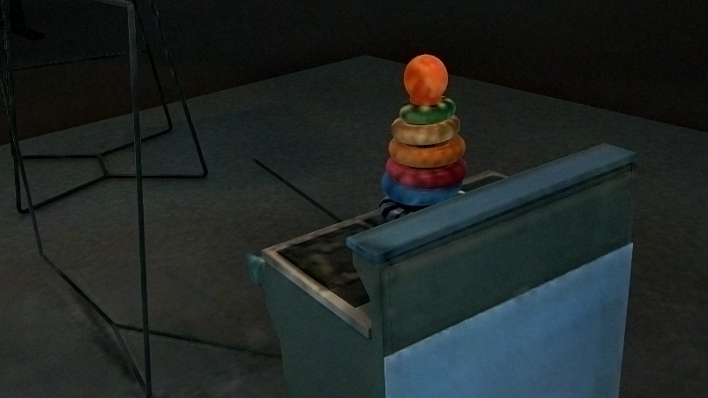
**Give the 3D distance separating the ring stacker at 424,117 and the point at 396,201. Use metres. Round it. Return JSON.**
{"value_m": 0.10}

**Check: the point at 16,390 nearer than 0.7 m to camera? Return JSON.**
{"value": false}

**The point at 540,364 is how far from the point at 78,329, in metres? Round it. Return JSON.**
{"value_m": 0.94}

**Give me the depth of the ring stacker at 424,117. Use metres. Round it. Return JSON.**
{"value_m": 0.87}

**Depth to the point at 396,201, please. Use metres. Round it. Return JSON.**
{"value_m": 0.91}

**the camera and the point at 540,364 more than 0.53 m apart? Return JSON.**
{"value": true}

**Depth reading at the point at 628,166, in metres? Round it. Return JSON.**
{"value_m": 0.88}

